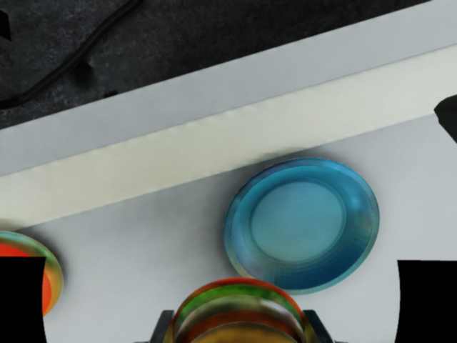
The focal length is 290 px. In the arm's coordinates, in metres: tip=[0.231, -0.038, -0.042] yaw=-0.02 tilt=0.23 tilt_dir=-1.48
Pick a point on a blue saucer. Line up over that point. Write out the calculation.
Blue saucer: pixel (331, 218)
Where the gripper would land: (235, 278)
Gap right in the image ≈ 0.065 m
Gap up in the image ≈ 0.047 m
Image right, in the arm's axes = (cos(yaw), sin(yaw)) = (cos(-0.02), sin(-0.02)) = (1.000, -0.020)
Image up, in the arm's axes = (-sin(yaw), cos(yaw)) = (0.020, 1.000)
Move = gap right × image right + gap up × image up = 0.065 × (1.000, -0.020) + 0.047 × (0.020, 1.000) = (0.066, 0.046) m
Goal = tip + move = (0.231, -0.038) + (0.066, 0.046) = (0.297, 0.008) m
Length of the move = √(0.066² + 0.046²) = 0.080 m
Lined up before the move (within 0.02 m)? 0.080 ≥ 0.02, so no
